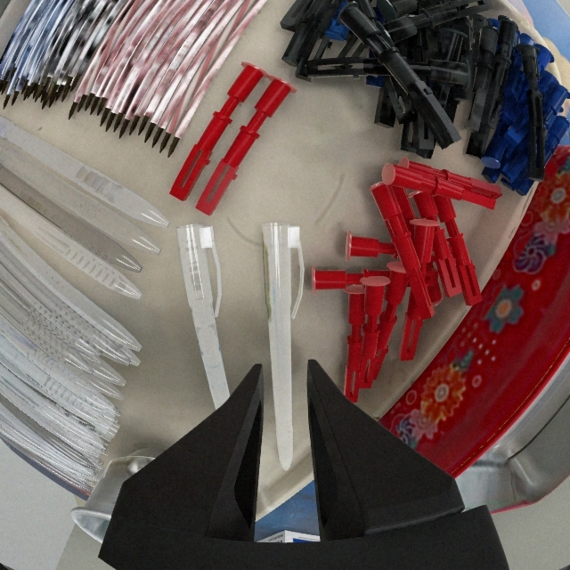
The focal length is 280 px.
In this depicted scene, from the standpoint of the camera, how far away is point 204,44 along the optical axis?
0.236 feet

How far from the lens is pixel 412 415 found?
112 millimetres

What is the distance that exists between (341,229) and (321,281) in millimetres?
21

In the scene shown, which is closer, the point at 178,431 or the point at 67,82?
the point at 67,82

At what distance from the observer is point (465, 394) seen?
0.294 ft

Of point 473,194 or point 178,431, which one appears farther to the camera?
point 178,431

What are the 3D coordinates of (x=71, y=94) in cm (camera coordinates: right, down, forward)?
(-9.1, -8.1, 7.7)

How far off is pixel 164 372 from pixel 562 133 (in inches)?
8.13

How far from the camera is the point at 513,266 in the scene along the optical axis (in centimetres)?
9.0

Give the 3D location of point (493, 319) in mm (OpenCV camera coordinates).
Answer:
(84, 14, 92)

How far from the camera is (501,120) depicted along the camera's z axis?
2.90 inches

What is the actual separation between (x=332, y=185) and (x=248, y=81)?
1.84 inches

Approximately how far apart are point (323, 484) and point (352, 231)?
3.54 inches

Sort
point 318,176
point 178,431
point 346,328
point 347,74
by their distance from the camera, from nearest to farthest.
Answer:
1. point 347,74
2. point 318,176
3. point 346,328
4. point 178,431

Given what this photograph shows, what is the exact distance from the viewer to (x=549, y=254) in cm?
7.3

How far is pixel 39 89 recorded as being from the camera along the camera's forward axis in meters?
0.067

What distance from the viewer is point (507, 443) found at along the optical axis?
0.157 m
